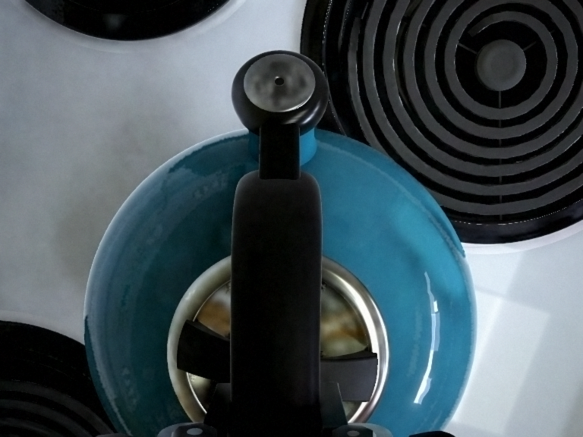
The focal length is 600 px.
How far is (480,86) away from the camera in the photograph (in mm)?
420

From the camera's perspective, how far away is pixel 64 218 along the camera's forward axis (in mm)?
401

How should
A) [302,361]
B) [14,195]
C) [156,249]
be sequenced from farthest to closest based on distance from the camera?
1. [14,195]
2. [156,249]
3. [302,361]

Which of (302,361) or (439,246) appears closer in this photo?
(302,361)

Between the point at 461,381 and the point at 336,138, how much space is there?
0.13 m

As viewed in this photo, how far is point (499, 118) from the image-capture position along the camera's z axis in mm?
382

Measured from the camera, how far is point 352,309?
25.1 cm

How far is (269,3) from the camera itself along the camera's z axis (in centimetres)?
38.4

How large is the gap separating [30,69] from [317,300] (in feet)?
0.97

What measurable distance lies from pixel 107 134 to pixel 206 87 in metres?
0.07

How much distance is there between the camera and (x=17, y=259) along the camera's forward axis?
0.40 m

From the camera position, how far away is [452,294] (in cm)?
27.4

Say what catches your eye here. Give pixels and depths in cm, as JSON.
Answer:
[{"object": "blue kettle", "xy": [428, 302], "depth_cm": 26.4}]

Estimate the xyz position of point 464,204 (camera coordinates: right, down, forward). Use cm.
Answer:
(11.1, -0.9, 38.9)

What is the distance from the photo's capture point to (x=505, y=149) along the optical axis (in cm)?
38.4

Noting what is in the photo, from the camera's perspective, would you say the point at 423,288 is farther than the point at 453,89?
No

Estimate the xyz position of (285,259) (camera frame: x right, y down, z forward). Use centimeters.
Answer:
(-0.2, 1.3, 18.6)

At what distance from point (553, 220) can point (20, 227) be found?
0.35 metres
